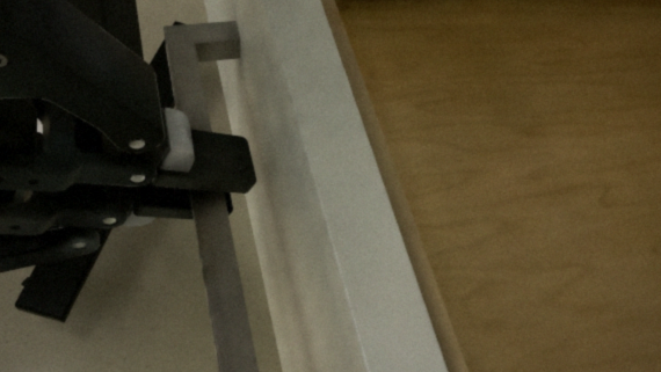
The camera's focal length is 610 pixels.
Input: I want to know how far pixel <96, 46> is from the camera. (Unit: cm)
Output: 16.6 cm
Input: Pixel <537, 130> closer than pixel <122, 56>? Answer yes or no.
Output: no
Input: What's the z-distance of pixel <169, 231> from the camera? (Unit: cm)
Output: 103.1 cm
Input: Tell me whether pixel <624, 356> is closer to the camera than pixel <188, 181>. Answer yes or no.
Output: no
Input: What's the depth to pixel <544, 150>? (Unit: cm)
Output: 32.7 cm
